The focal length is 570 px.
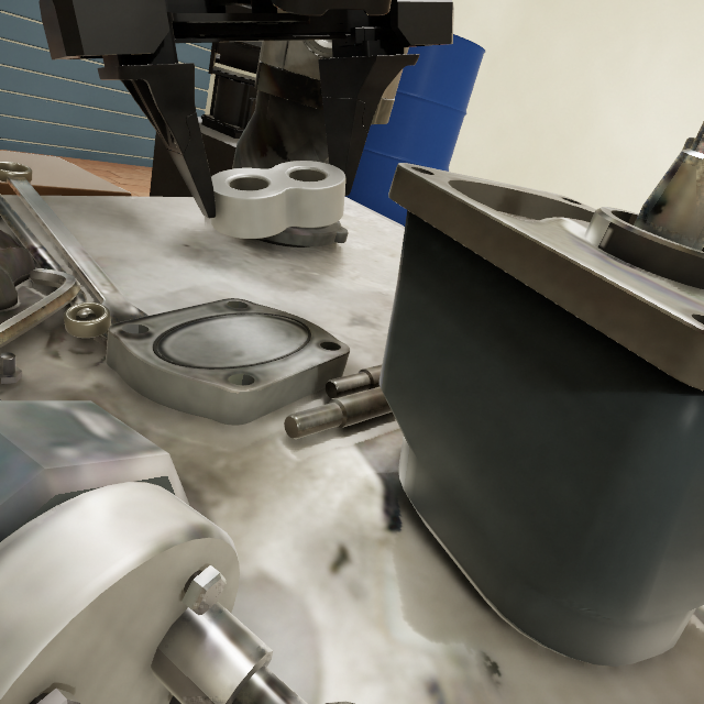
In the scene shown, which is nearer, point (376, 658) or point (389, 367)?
point (376, 658)

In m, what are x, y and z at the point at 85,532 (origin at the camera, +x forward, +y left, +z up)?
(0.097, 0.045, -0.031)

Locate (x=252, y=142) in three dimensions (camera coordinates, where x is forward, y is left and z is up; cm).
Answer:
(42.3, 7.4, 15.5)

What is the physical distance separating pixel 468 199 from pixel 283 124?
0.285 meters

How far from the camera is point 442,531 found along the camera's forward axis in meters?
0.202

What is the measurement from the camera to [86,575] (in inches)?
3.56

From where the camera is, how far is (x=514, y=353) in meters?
0.161

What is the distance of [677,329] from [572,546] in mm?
64

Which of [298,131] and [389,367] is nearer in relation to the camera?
[389,367]

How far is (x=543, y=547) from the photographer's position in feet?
0.518

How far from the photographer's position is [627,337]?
127 millimetres

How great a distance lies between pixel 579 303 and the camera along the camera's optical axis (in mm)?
137

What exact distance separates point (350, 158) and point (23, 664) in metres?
0.276

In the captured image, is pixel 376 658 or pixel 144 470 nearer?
pixel 144 470

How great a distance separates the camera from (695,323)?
0.381 ft

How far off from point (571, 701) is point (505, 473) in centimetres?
6.8

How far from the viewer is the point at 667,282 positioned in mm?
144
